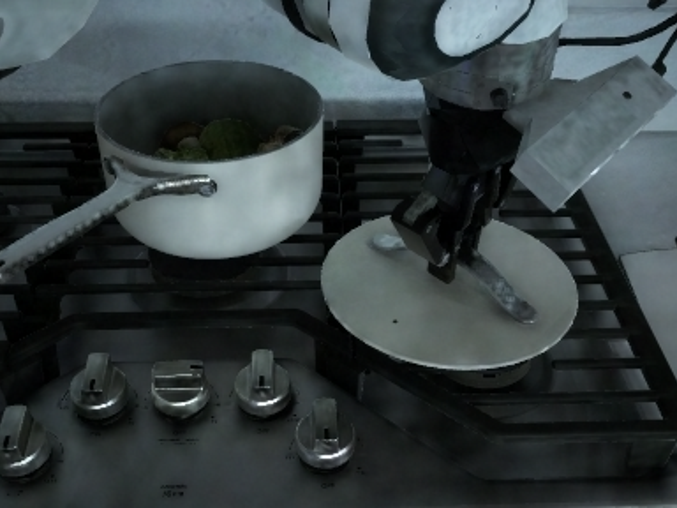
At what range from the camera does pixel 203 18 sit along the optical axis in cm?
97.0

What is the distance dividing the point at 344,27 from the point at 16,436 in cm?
37.3

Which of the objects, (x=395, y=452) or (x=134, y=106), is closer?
(x=395, y=452)

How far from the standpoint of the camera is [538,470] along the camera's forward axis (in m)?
0.674

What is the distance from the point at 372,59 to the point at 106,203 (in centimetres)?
29.3

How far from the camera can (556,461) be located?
26.81 inches

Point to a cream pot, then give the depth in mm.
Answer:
[133,115], 831 mm

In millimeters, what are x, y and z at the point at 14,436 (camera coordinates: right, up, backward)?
(-223, -126, -604)

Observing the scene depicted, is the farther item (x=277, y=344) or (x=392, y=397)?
(x=277, y=344)

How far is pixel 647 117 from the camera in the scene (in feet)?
1.761

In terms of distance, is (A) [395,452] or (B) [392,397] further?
(B) [392,397]

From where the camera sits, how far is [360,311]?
2.157ft

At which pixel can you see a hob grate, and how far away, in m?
(41, 334), 0.695 m

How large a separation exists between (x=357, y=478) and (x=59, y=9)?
1.455 feet

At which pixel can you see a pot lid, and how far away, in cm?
(397, 297), 67.2 cm

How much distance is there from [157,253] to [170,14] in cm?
29.2

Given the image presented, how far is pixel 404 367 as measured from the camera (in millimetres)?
669

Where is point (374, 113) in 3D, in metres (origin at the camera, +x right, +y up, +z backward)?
(0.043, 0.168, -1.048)

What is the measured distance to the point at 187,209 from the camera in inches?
28.21

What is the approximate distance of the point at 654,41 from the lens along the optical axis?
1.009 m
